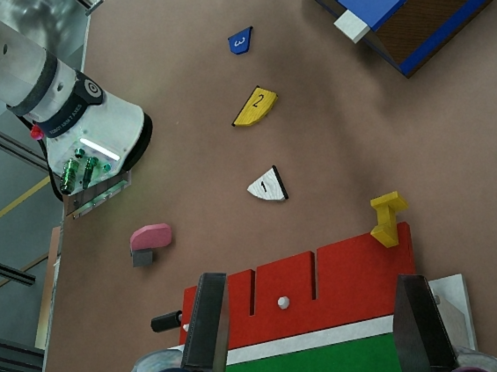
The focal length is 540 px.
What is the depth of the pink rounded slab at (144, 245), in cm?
82.3
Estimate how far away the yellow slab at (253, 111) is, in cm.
86.1
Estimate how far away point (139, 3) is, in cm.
132.4
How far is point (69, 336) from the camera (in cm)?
90.8
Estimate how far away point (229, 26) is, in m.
1.027
